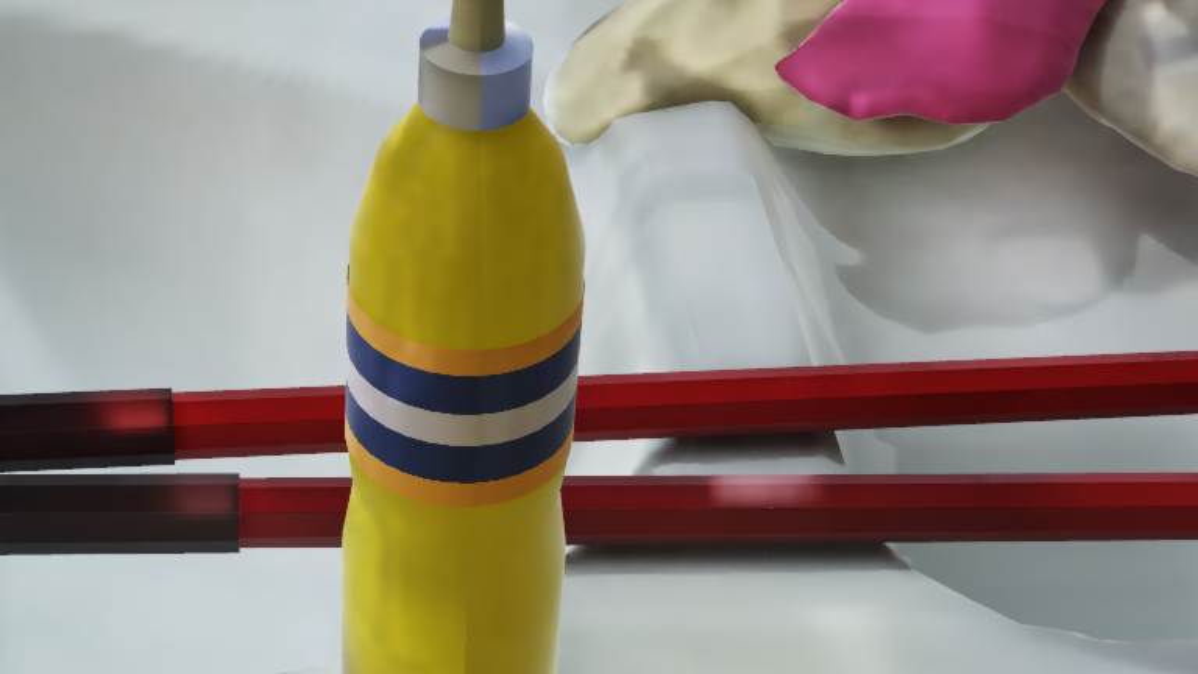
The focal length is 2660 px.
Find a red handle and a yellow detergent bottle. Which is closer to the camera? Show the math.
Red handle: at (673, 506), depth ≈ 83.6 cm
Yellow detergent bottle: at (423, 368), depth ≈ 67.5 cm
Compare the depths: 67.5 < 83.6
Closer: yellow detergent bottle
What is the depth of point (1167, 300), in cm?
110.2
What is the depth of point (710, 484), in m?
0.841
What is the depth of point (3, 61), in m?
1.127
